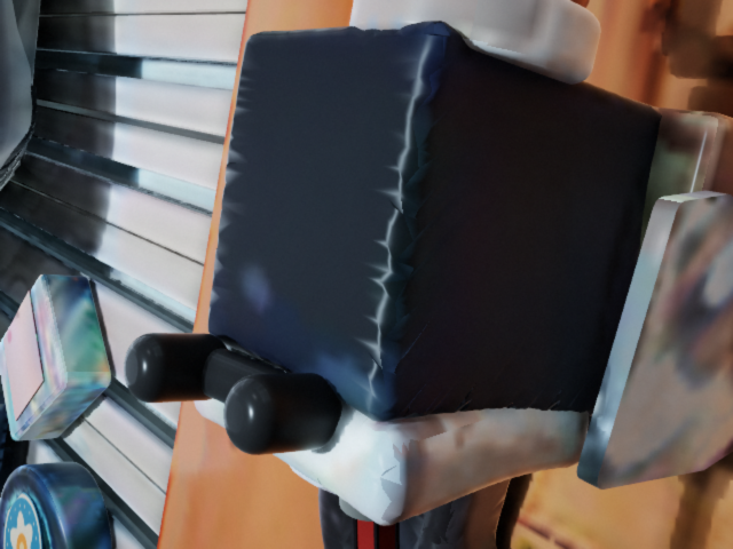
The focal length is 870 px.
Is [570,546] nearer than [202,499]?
Yes

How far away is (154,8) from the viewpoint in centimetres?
35.9

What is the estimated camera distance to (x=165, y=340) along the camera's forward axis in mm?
119

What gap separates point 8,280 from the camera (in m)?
0.481

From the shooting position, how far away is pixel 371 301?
0.343ft

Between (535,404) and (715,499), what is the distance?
0.196 feet

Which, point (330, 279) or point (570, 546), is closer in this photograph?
point (330, 279)

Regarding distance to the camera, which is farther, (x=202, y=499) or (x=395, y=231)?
(x=202, y=499)

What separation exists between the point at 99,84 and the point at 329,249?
0.322 meters

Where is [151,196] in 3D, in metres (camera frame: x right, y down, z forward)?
(-0.088, -0.032, 0.354)

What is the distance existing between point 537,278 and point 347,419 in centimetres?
3.5

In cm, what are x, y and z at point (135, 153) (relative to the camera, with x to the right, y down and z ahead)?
(-9.7, -5.1, 36.5)

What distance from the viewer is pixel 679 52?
0.170 meters

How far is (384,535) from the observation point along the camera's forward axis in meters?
0.121

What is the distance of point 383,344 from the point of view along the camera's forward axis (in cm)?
10.3

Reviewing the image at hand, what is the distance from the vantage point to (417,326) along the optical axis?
10.5 centimetres

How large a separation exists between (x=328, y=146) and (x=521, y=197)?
27mm

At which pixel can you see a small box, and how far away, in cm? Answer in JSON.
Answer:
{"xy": [42, 373], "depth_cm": 36.9}
